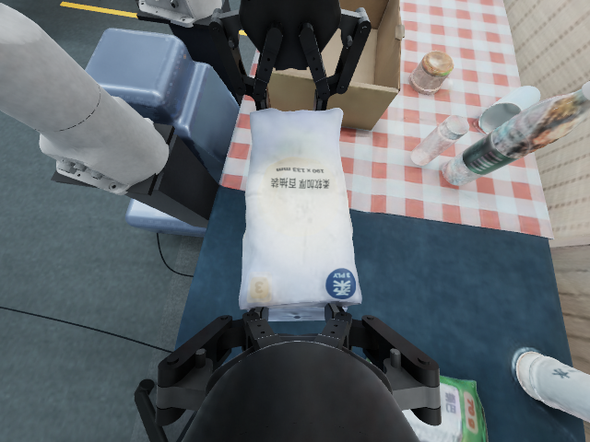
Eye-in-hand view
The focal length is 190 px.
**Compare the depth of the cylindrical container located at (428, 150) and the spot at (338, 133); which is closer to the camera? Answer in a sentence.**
The spot at (338, 133) is closer.

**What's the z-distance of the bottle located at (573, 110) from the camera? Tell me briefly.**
Roughly 24.2 centimetres from the viewpoint.

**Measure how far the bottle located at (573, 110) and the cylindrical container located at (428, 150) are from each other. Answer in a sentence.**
The distance is about 16.8 centimetres.

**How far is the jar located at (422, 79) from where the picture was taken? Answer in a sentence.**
I'd estimate 46.4 centimetres.

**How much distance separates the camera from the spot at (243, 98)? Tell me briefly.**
46.3 centimetres or so.

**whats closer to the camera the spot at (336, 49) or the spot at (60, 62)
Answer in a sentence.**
Pretty sure it's the spot at (60, 62).

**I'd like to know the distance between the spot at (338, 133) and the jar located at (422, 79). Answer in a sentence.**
I get 45.3 centimetres.

